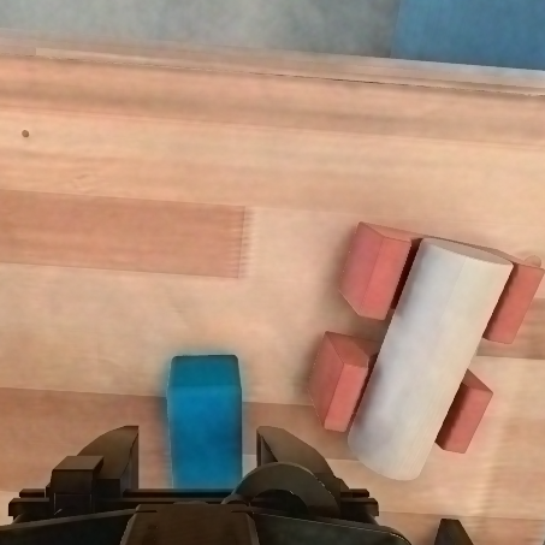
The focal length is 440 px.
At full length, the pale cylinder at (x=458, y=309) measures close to 9.0 centimeters.
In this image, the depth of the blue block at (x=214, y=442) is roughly 17.5 centimeters.
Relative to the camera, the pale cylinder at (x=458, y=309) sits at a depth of 14.5 centimeters.
